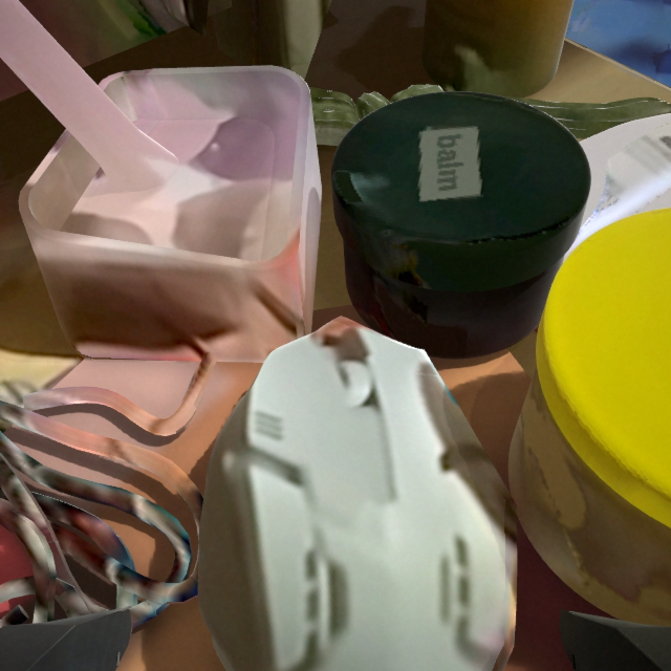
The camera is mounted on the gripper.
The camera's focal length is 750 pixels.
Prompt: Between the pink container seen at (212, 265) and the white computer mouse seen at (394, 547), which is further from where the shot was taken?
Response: The pink container

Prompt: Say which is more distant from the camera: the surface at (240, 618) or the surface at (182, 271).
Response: The surface at (182, 271)

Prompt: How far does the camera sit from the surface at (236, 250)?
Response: 10.0 inches

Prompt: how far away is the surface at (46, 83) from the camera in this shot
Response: 8.8 inches

